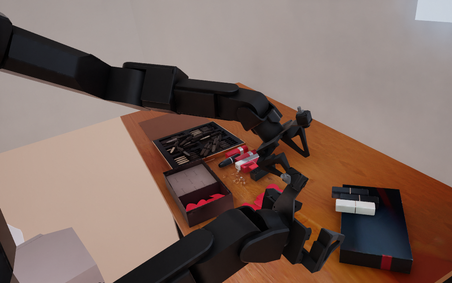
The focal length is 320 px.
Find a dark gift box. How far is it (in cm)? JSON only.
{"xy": [393, 252], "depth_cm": 57.7}
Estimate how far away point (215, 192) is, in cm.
82.5
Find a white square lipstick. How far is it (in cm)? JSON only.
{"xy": [369, 210], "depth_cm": 65.6}
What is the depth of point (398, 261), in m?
0.569
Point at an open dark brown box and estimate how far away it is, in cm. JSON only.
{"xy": [193, 216], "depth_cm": 74.0}
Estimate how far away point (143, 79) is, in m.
0.787
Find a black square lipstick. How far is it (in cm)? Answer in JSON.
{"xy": [360, 192], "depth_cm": 69.8}
